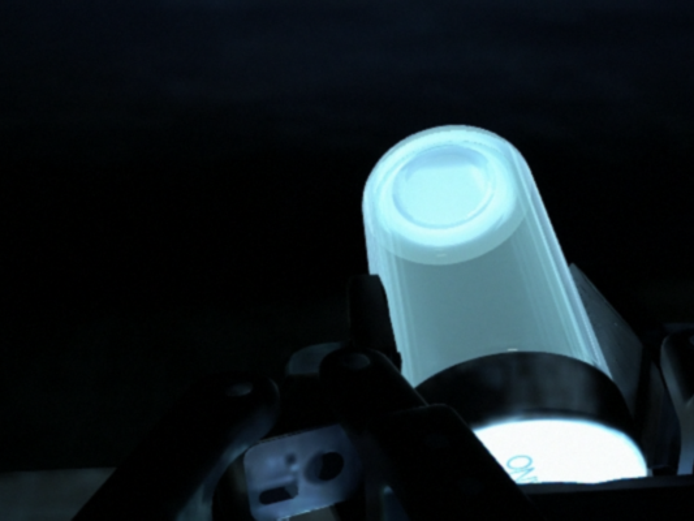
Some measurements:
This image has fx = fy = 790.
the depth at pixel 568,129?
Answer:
33.5 centimetres
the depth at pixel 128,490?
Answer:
9.5 centimetres
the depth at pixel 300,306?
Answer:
38.7 centimetres
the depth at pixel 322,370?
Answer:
12.2 centimetres
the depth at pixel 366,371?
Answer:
12.1 centimetres
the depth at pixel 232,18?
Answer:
29.2 centimetres
